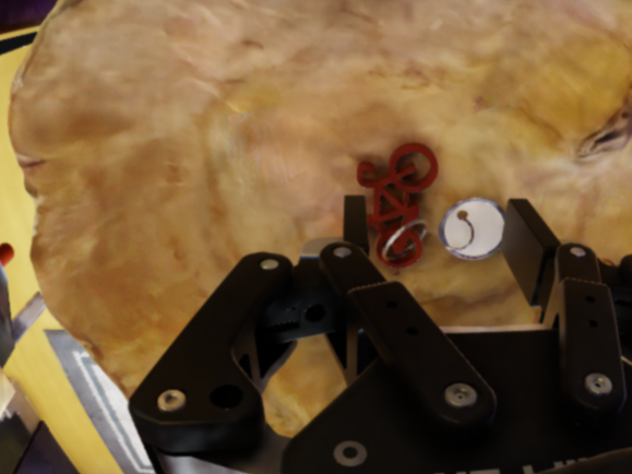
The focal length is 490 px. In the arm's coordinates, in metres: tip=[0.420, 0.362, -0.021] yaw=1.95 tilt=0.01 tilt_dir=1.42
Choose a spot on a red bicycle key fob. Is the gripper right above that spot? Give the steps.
Red bicycle key fob: at (410, 212)
Spot straight below the gripper: (422, 186)
Error right in the picture ≈ -0.005 m
Error up in the picture ≈ -0.012 m
Picture right, in the arm's axes = (cos(yaw), sin(yaw)) = (cos(1.95), sin(1.95)) = (-0.370, 0.929)
Picture up, in the arm's axes = (-sin(yaw), cos(yaw)) = (-0.929, -0.370)
Move = error right × picture right + error up × picture up = -0.005 × (-0.370, 0.929) + (-0.012) × (-0.929, -0.370) = (0.013, 0.000) m
New position = tip + move = (0.420, 0.362) + (0.013, 0.000) = (0.433, 0.362) m
Distance to move = √(0.013² + 0.000²) = 0.013 m
Lined up (within 0.02 m)? 0.013 < 0.02, so yes
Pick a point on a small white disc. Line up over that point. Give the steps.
Small white disc: at (469, 244)
Spot straight below the gripper: (422, 186)
Error right in the picture ≈ 0.023 m
Error up in the picture ≈ -0.026 m
Picture right, in the arm's axes = (cos(yaw), sin(yaw)) = (cos(1.95), sin(1.95)) = (-0.370, 0.929)
Picture up, in the arm's axes = (-sin(yaw), cos(yaw)) = (-0.929, -0.370)
Move = error right × picture right + error up × picture up = 0.023 × (-0.370, 0.929) + (-0.026) × (-0.929, -0.370) = (0.016, 0.031) m
New position = tip + move = (0.420, 0.362) + (0.016, 0.031) = (0.436, 0.393) m
Distance to move = √(0.016² + 0.031²) = 0.035 m
Lined up before the move (within 0.02 m)? 0.035 ≥ 0.02, so no
